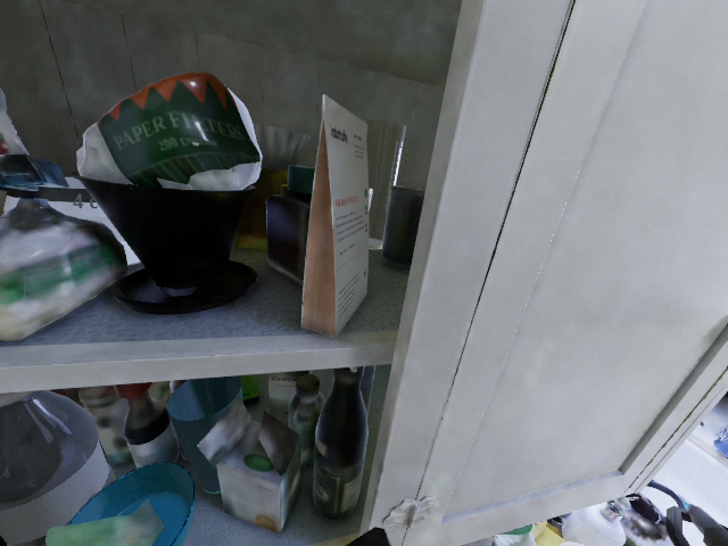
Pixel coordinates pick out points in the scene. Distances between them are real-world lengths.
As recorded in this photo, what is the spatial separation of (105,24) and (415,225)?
0.457 meters

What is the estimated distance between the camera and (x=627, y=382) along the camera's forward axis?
11.17 inches

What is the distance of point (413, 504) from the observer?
0.851 feet

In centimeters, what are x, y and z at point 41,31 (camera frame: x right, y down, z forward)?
(-38.4, -28.8, 30.0)

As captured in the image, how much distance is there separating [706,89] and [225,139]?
1.041 feet

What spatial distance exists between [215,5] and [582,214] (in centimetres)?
40.2

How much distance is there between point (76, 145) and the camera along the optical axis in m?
0.347

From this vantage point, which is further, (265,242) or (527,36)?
(265,242)

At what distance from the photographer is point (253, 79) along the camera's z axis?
0.362m

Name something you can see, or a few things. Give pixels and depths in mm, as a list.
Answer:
- black coffee dripper [184, 234]: 196 mm
- blue container [116, 498]: 306 mm
- white box [249, 464]: 284 mm

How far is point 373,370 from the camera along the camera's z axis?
373 millimetres

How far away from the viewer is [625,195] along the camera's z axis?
177 millimetres

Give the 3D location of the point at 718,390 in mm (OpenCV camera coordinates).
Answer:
(467, 155, 333)

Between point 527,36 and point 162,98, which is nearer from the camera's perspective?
point 527,36

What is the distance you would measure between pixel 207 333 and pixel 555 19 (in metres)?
0.269

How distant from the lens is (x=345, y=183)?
0.179m

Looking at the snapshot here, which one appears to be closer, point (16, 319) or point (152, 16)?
point (16, 319)

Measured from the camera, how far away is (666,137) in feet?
0.545
